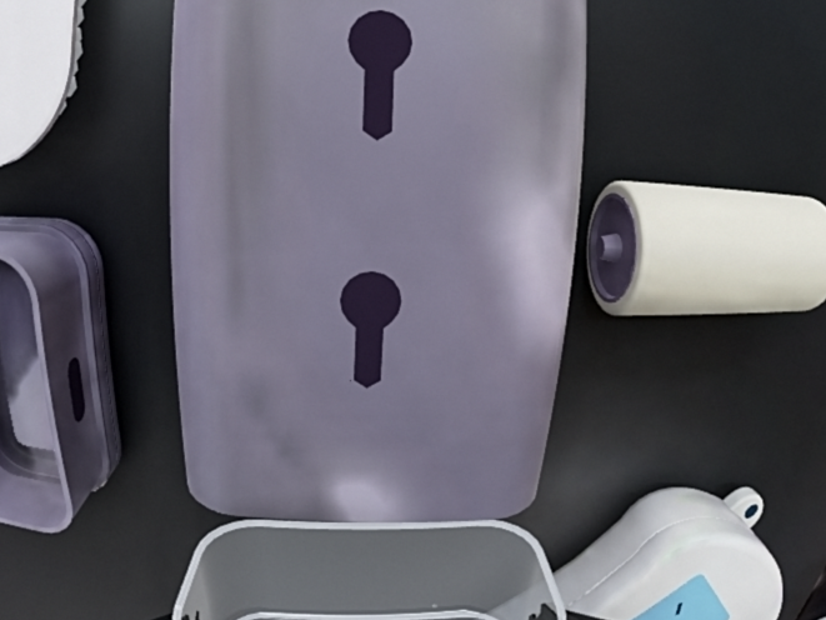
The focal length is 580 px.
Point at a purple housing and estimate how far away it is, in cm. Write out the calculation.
Pixel: (294, 191)
Edges: (170, 169), (581, 180)
Apparent size = sqrt((581 - 170)**2 + (180 - 169)**2) = 411 px
True size ~ 6.8 cm
Depth = focal length * true size / apparent size = 580 * 6.8 / 411 = 9.6 cm
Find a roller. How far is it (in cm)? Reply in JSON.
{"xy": [796, 244], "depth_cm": 10.4}
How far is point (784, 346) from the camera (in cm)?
14.0
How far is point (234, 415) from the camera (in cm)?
9.6
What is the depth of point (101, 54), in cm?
12.6
